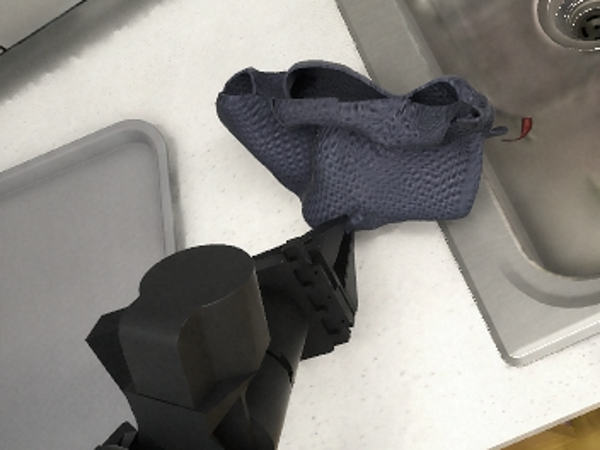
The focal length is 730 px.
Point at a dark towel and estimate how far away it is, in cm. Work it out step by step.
Location: (380, 183)
Endpoints: (233, 135), (482, 164)
Span in the image = sqrt((482 - 233)**2 + (164 - 135)**2) = 251 px
Actual span ~ 19.6 cm
Distance from the camera = focal length * actual span / span in the image = 730 * 19.6 / 251 = 57.0 cm
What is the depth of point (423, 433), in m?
0.54
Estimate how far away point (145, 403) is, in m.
0.35
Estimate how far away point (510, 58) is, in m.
0.76
